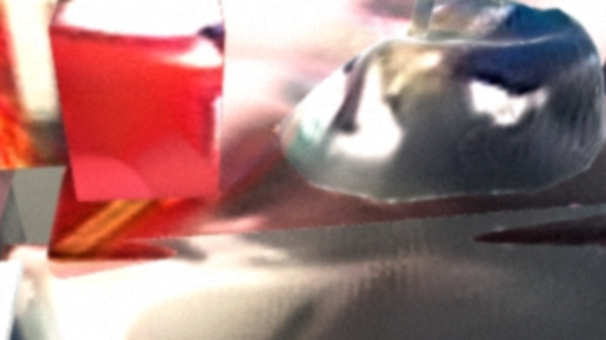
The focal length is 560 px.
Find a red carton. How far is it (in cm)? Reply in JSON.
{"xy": [130, 132], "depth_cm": 37.4}
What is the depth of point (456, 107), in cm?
40.8
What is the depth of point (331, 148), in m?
0.43
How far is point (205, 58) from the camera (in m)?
0.35
